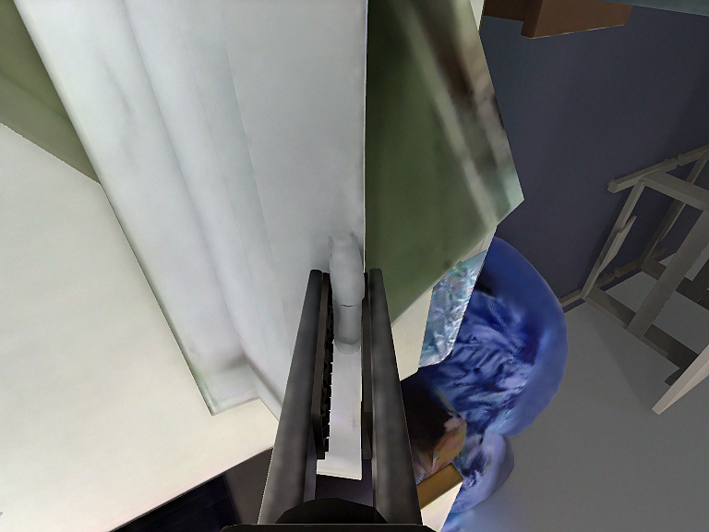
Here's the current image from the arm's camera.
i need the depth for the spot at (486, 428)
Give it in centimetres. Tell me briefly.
Roughly 158.1cm.
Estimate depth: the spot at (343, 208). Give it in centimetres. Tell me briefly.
Depth: 11.3cm.
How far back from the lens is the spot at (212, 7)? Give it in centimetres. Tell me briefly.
Estimated at 8.6cm.
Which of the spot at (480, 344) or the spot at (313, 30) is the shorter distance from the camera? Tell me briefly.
The spot at (313, 30) is nearer.
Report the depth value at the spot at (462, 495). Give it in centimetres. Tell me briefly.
Roughly 162.3cm from the viewpoint.
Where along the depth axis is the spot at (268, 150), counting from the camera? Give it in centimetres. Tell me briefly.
The spot at (268, 150) sits about 10.3cm away.
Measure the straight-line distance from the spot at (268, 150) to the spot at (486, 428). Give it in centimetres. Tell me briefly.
170.5cm
